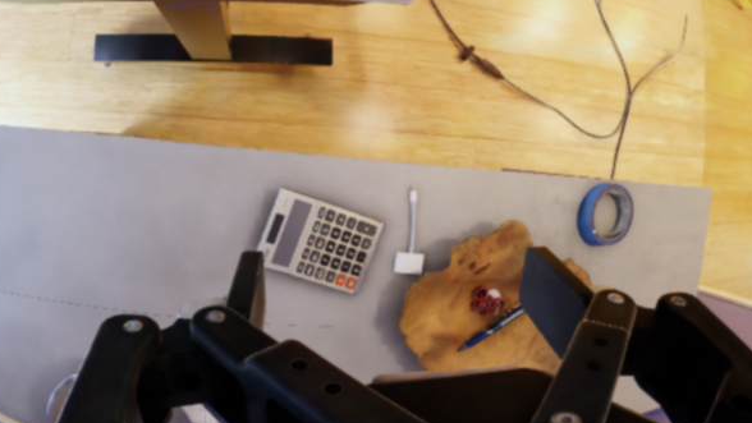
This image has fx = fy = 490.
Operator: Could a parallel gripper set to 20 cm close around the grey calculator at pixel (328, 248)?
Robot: yes
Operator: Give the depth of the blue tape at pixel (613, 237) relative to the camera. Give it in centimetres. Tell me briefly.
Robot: About 66.8 cm from the camera.
